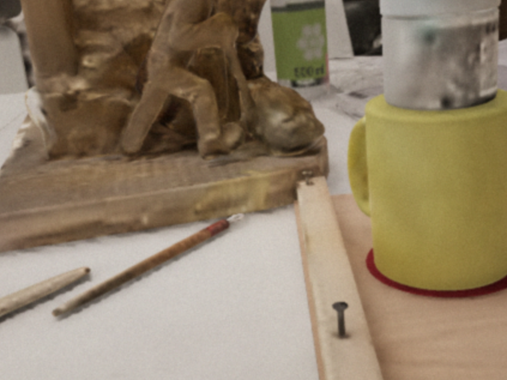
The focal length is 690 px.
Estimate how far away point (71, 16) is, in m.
0.614
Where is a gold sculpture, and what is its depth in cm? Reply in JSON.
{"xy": [95, 158], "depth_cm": 60.0}
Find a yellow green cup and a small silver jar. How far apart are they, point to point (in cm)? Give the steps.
Yellow green cup: at (429, 185), depth ~ 34.9 cm
Small silver jar: at (435, 48), depth ~ 33.4 cm
Difference in the image plane ~ 6.6 cm
Depth difference = 34.9 - 33.4 = 1.5 cm
Distance = sqrt(difference in the image plane**2 + depth difference**2) = sqrt(6.6**2 + 1.5**2) = 6.8 cm
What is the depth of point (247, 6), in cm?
65.2
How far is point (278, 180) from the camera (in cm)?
51.8
